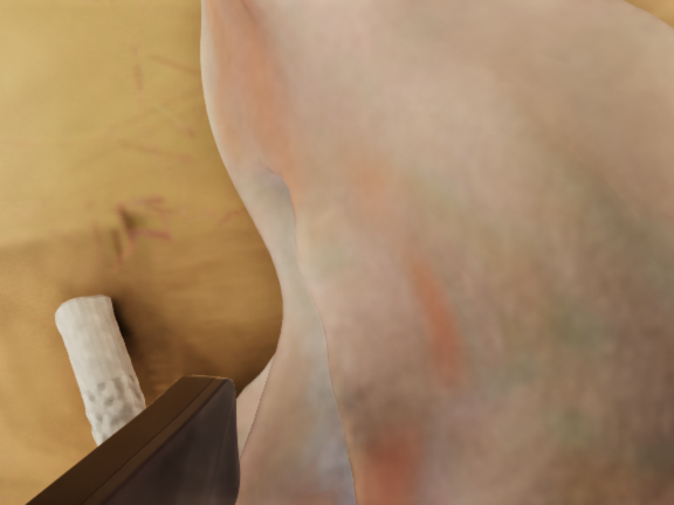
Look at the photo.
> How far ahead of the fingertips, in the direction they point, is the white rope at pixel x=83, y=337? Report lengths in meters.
0.036 meters
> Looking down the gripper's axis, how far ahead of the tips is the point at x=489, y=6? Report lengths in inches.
0.2 inches
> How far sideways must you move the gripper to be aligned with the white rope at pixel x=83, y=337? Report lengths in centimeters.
9.7 centimeters to the left
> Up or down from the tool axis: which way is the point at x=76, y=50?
up
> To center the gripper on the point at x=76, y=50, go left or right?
left
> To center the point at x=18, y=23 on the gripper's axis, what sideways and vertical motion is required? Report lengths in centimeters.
11.5 centimeters to the left; 7.8 centimeters up
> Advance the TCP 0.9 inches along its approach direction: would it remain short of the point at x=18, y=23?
yes
